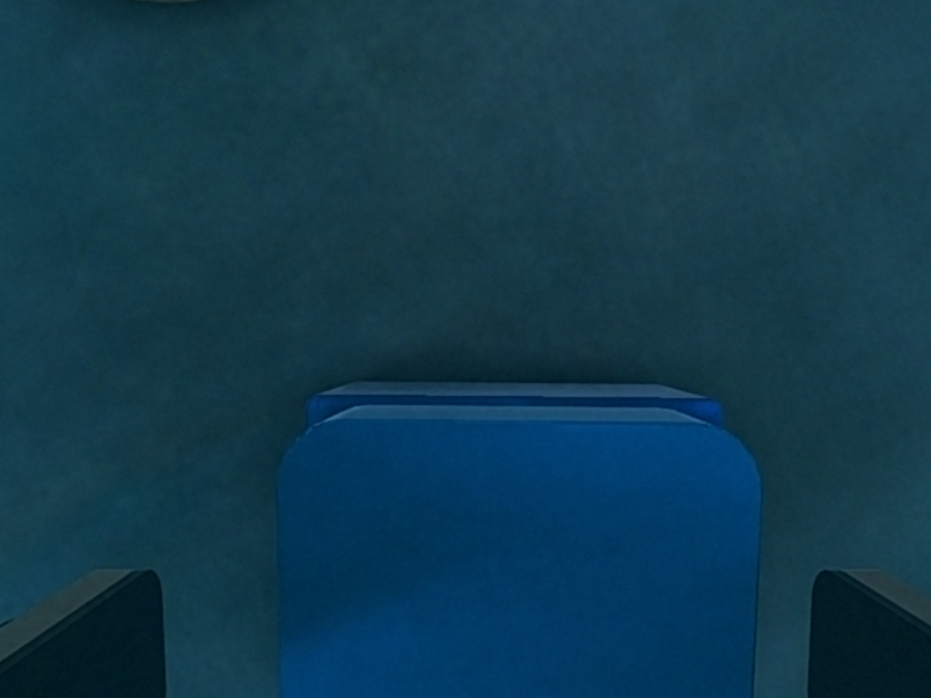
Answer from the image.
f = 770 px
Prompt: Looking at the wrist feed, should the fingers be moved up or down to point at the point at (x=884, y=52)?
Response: Up

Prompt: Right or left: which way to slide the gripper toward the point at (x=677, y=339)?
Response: Right

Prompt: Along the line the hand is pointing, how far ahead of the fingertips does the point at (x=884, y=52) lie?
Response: 47 millimetres

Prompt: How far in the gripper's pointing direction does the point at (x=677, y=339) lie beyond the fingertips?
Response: 48 millimetres

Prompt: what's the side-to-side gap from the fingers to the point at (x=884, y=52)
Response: Right by 76 millimetres

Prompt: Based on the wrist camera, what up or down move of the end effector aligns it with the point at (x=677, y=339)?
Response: Up by 40 millimetres

